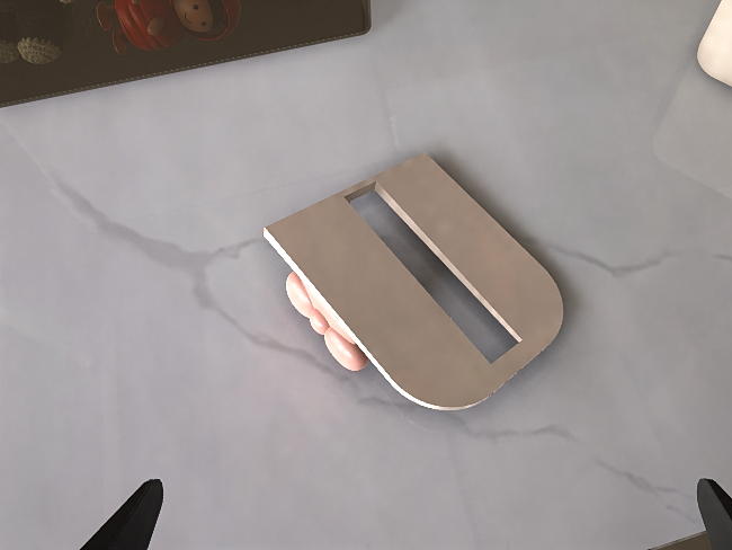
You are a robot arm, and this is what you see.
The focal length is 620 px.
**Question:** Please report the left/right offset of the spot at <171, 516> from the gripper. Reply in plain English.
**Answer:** With respect to the gripper tips, the lateral displacement of the spot at <171, 516> is 12.4 centimeters to the left.

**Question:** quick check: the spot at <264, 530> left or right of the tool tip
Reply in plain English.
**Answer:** To bring the tool in line with the spot at <264, 530>, nudge it left.

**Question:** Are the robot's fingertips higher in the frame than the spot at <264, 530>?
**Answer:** Yes.

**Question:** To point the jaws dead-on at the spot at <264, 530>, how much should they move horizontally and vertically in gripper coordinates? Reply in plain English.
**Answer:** Aligning the claw with the spot at <264, 530> in the gripper frame takes 7.9 centimeters to the left and 16.3 centimeters down.

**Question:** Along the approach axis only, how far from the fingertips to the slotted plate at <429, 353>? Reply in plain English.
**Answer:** The approach depth from the fingertips to the slotted plate at <429, 353> is about 14.6 centimeters.

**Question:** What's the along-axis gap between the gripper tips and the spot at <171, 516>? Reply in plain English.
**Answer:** Looking down the gripper's axis, the fingertips are behind the spot at <171, 516> by 10.5 centimeters.

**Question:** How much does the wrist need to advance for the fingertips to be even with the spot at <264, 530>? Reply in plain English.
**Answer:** Moving straight along its axis, the tool tip reaches the level of the spot at <264, 530> after 10.0 centimeters.

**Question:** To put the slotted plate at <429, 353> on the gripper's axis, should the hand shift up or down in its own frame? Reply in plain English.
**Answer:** To aim directly at the slotted plate at <429, 353>, the end effector must shift, in its own frame, down.

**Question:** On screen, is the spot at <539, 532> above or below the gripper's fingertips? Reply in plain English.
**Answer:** The spot at <539, 532> appears below the gripper's fingertips in the image.

